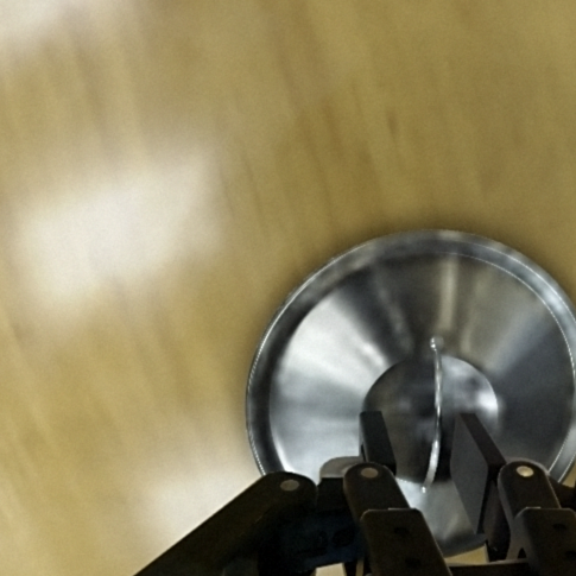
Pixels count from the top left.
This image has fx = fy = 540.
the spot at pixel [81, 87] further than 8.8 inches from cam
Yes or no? No
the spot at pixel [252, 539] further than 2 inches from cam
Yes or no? Yes
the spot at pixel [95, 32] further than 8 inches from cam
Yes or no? No
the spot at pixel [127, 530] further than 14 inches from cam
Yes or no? No
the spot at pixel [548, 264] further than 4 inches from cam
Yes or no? Yes
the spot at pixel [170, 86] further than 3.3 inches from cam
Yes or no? Yes
